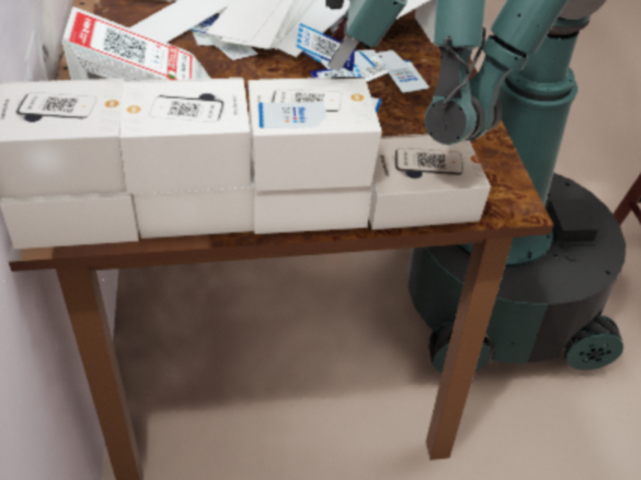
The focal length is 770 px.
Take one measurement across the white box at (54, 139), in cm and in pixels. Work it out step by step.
Actual span ≈ 15.2 cm
Edge pixels: (52, 81), (56, 194)
Apparent span = √((56 - 52)² + (194 - 81)²) = 113 px
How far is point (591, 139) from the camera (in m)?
2.565
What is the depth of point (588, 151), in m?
2.515
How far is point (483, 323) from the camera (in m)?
1.362
